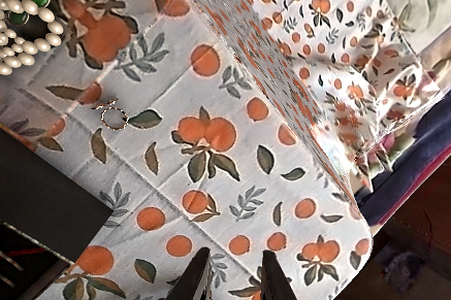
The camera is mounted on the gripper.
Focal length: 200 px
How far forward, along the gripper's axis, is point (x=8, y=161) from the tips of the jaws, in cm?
4 cm
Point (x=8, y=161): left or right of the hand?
Left
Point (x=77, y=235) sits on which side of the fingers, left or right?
Left
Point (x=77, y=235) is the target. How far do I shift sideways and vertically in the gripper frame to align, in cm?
9 cm left, 1 cm down
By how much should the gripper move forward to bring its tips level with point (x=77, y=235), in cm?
2 cm
